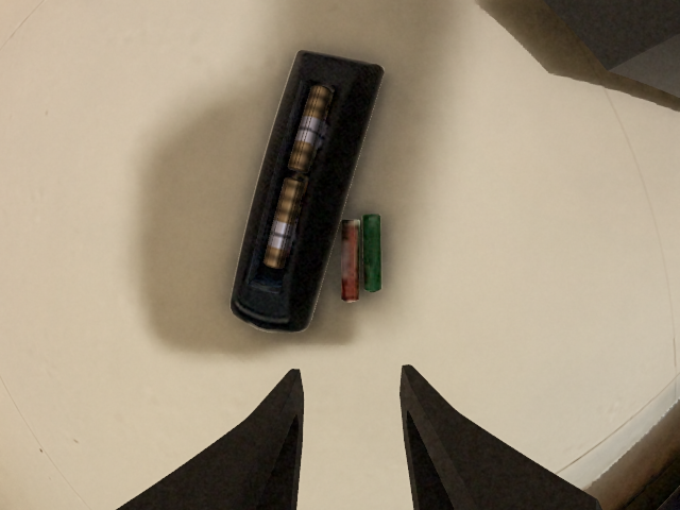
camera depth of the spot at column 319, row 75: 164 millimetres
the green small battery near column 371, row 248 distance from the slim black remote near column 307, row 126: 72 millimetres
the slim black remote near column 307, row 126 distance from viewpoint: 168 millimetres
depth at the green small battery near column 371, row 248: 182 millimetres
